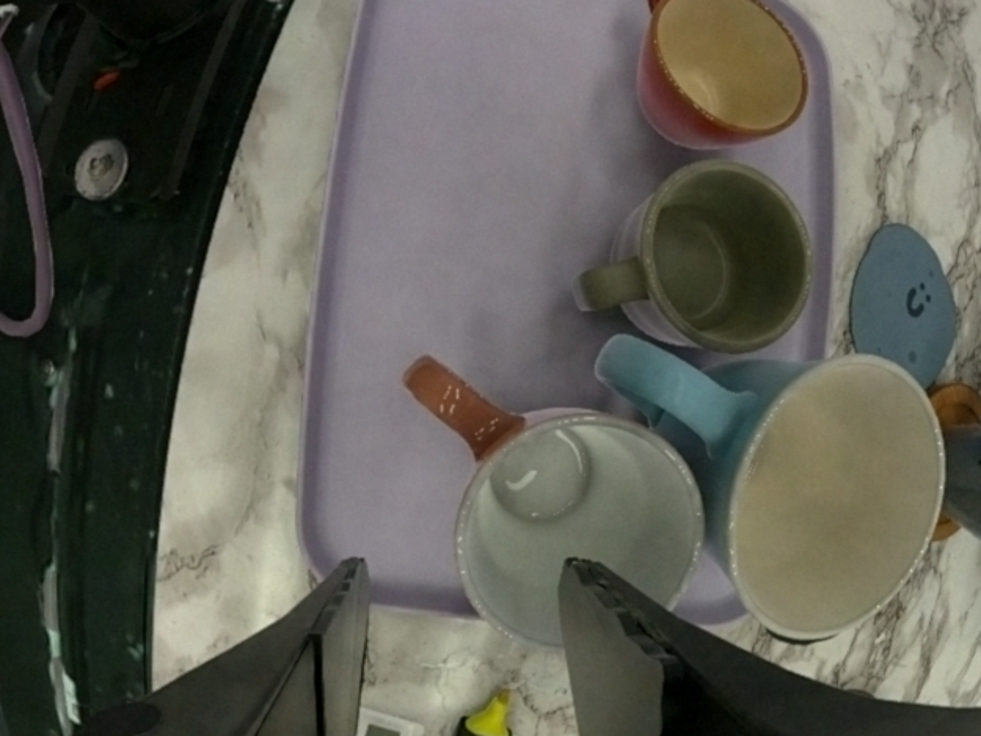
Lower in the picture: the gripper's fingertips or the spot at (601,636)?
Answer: The spot at (601,636)
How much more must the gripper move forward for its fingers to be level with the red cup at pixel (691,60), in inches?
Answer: 7.5 inches
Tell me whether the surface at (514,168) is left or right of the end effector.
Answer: Right
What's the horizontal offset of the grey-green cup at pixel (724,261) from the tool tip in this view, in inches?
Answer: Right 4.2 inches
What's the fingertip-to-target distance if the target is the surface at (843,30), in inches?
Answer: 12.8 inches
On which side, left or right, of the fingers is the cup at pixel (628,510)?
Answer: Right
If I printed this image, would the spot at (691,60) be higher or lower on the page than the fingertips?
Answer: Higher
